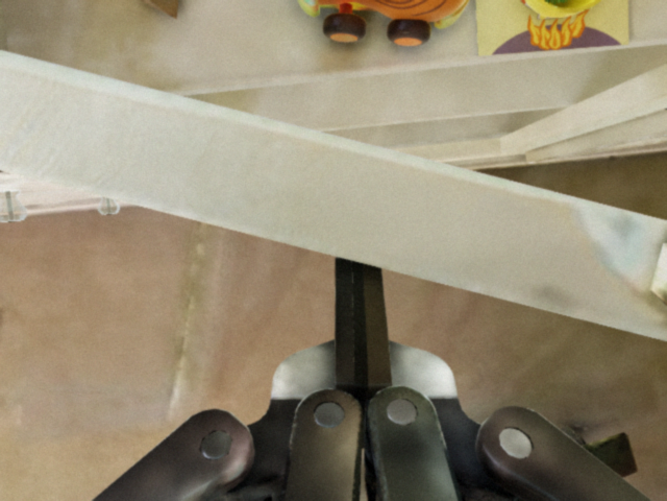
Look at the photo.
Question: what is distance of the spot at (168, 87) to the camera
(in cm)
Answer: 39.4 cm.

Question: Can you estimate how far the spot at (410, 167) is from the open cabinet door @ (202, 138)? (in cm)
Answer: 4.4 cm.

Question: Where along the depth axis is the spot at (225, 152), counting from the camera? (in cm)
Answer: 11.9 cm.

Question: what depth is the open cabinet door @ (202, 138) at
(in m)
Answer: 0.119 m.

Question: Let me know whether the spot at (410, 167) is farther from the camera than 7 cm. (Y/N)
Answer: Y.

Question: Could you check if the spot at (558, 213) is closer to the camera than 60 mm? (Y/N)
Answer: N.

